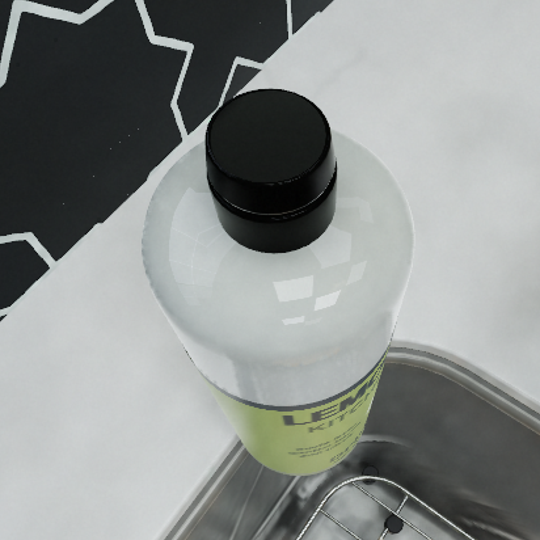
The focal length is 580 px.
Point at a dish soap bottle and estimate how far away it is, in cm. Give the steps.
Location: (273, 376)
Edge pixels: (187, 352), (412, 217)
Apparent span = sqrt((412 - 187)^2 + (352 - 217)^2) = 262 px
Actual span ≈ 5.8 cm
Distance from the camera = focal length * actual span / apparent span = 580 * 5.8 / 262 = 12.8 cm
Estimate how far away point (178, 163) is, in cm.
13.0
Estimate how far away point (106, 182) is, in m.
0.309
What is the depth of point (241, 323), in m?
0.113
